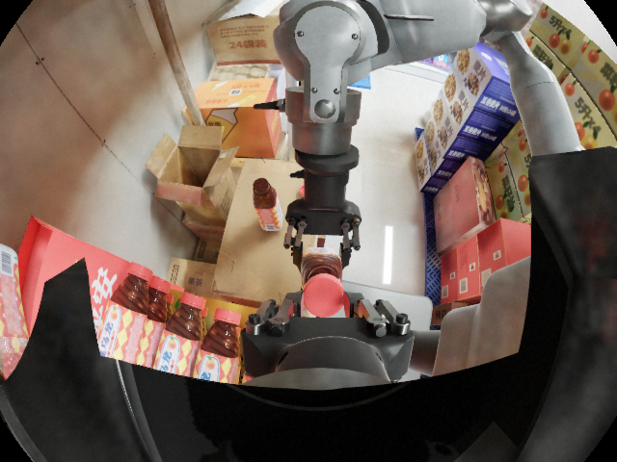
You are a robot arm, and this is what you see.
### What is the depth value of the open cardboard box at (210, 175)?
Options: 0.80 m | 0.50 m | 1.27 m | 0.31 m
0.80 m

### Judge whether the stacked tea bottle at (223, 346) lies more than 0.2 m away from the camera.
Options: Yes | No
Yes

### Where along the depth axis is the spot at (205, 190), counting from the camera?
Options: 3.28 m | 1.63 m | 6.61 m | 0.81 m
0.81 m

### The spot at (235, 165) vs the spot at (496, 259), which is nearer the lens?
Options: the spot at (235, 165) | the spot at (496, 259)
the spot at (496, 259)

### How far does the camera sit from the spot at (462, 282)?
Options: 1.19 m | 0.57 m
1.19 m

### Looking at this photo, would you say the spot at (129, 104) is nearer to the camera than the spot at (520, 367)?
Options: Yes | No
No

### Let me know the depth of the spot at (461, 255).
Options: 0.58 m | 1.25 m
1.25 m

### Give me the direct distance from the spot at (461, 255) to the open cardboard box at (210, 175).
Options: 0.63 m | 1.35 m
1.35 m

